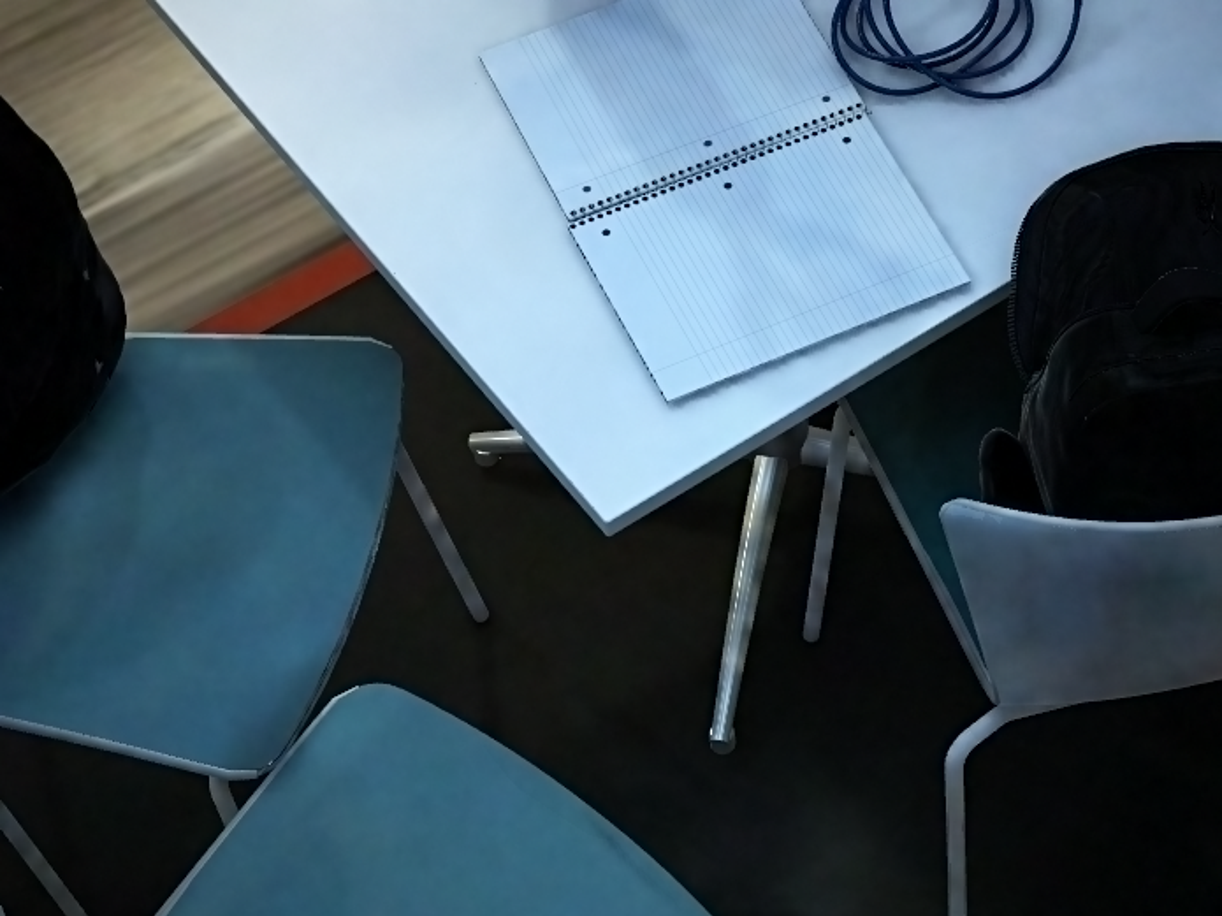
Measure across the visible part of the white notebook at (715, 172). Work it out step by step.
Actual span ≈ 27.4 cm
Opposite edges: (576, 245), (859, 98)
Apparent span = √((859 - 576)² + (245 - 98)²) = 319 px
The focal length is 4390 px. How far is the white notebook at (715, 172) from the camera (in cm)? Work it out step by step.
Depth = focal length × actual span / apparent span = 4390 × 27.4 / 319 = 377.1 cm
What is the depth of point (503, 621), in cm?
424.5
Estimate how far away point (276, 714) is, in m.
3.631
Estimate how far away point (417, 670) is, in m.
4.218
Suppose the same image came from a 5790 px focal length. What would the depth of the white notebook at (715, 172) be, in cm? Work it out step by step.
Depth = focal length × actual span / apparent span = 5790 × 27.4 / 319 = 497.3 cm
